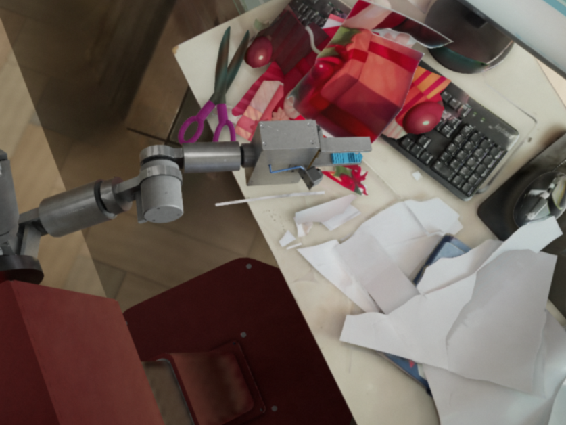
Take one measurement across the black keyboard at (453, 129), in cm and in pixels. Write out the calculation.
True span: about 14.9 cm
Opposite edges: (423, 170), (476, 100)
Span in pixels = sqrt((476 - 423)^2 + (170 - 100)^2) = 88 px
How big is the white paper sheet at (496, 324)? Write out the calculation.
True span: about 20.2 cm
Opposite edges: (486, 380), (511, 250)
Span in pixels = sqrt((511 - 486)^2 + (380 - 250)^2) = 132 px
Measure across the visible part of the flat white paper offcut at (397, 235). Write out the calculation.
True span: about 11.0 cm
Opposite edges: (372, 217), (427, 257)
Span in pixels = sqrt((427 - 372)^2 + (257 - 217)^2) = 68 px
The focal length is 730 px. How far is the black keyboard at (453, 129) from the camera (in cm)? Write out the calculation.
Distance from the camera = focal length * true span / span in pixels = 730 * 14.9 / 88 = 123.6 cm
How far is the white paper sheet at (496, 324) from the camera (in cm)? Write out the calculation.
Distance from the camera = focal length * true span / span in pixels = 730 * 20.2 / 132 = 111.7 cm
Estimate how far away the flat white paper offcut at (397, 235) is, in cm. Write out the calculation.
Distance from the camera = focal length * true span / span in pixels = 730 * 11.0 / 68 = 118.1 cm
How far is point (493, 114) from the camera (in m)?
1.211
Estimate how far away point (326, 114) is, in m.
1.175
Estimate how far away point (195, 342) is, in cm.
166.6
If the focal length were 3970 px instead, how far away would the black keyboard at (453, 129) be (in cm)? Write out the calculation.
Distance from the camera = focal length * true span / span in pixels = 3970 * 14.9 / 88 = 672.2 cm
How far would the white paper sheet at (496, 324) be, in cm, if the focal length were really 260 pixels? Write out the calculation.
Distance from the camera = focal length * true span / span in pixels = 260 * 20.2 / 132 = 39.8 cm
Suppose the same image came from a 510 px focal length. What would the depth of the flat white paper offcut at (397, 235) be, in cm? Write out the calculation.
Distance from the camera = focal length * true span / span in pixels = 510 * 11.0 / 68 = 82.5 cm
